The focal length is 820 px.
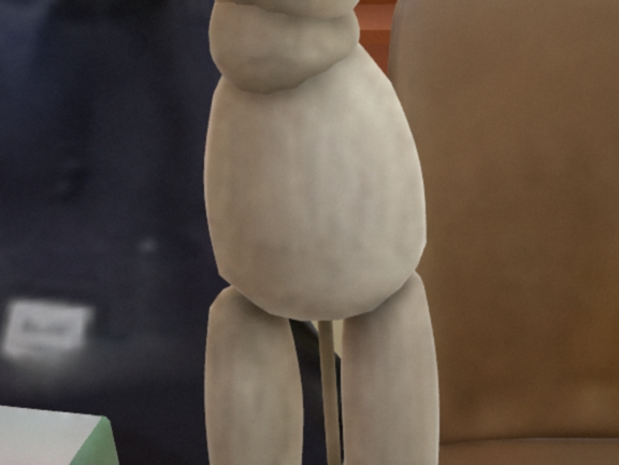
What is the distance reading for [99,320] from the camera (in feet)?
2.390

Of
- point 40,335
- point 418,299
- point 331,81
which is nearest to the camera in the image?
point 331,81

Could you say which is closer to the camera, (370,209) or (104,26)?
(370,209)

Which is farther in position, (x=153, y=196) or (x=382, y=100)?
(x=153, y=196)

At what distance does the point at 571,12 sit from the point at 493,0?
0.246 ft

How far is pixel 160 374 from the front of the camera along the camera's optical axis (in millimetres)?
739

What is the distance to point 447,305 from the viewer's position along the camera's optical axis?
78.4 centimetres

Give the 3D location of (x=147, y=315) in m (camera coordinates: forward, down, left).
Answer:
(0.738, 0.075, 0.145)

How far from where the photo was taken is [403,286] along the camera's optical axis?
142mm

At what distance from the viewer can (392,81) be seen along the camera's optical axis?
736 millimetres

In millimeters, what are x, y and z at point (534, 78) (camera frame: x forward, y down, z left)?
(754, -144, -210)

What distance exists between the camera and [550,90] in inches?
29.82

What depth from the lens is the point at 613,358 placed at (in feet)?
2.730

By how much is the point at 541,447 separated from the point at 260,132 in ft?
2.579

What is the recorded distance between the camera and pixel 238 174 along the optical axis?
5.07 inches

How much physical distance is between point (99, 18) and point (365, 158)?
718mm

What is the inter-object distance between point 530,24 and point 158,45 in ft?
1.128

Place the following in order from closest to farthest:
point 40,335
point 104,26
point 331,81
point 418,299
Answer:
point 331,81 < point 418,299 < point 40,335 < point 104,26

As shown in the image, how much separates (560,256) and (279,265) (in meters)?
0.715

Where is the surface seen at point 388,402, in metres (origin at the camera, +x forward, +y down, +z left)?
(0.146, 0.030, -0.014)

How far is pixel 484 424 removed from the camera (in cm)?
84.1

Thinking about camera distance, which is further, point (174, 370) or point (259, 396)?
point (174, 370)

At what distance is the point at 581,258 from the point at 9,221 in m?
0.544
